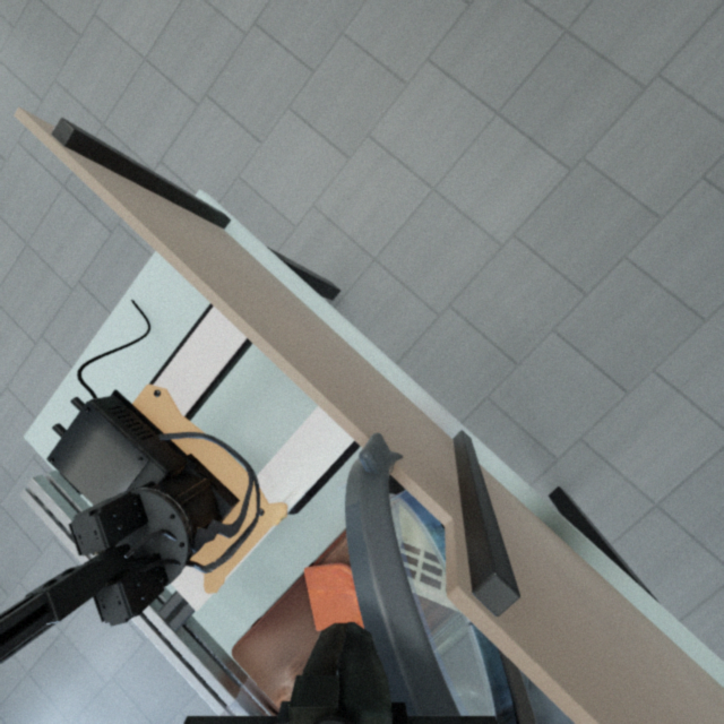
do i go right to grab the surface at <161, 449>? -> no
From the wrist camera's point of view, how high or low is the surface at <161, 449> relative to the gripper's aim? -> Looks like 4.9cm up.
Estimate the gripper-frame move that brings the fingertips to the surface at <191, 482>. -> You'd move 17.9cm left, 1.4cm up and 25.8cm forward.
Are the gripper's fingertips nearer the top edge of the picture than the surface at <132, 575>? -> No.
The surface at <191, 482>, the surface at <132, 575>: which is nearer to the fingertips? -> Closest is the surface at <132, 575>.
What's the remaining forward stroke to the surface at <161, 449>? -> Approximately 25.8cm.
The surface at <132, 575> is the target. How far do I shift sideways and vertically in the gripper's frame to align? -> You'd move 19.2cm left and 4.7cm down.
